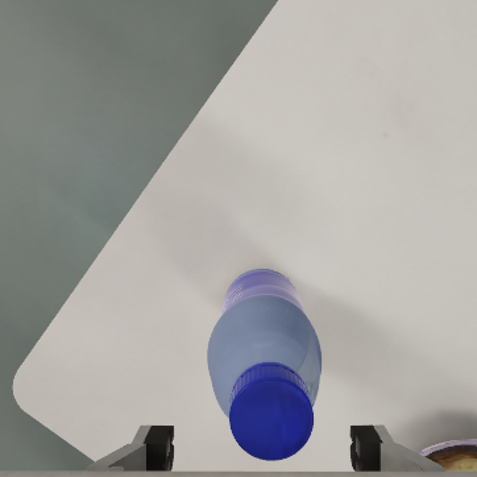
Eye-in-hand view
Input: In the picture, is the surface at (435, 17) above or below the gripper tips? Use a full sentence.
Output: In the picture, the surface at (435, 17) is above the gripper tips.
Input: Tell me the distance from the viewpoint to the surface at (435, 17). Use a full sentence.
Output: Measured from the camera, the surface at (435, 17) is 0.410 m away.
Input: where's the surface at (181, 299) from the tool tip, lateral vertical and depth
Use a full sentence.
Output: In the end effector's own frame, reaching the surface at (181, 299) takes a move of 0.072 m to the left, 0.014 m up and 0.218 m forward.
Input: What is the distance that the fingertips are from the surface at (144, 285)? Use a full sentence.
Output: Right now, the surface at (144, 285) is 0.245 m from the gripper tips.
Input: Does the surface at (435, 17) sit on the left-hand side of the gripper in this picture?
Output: No.
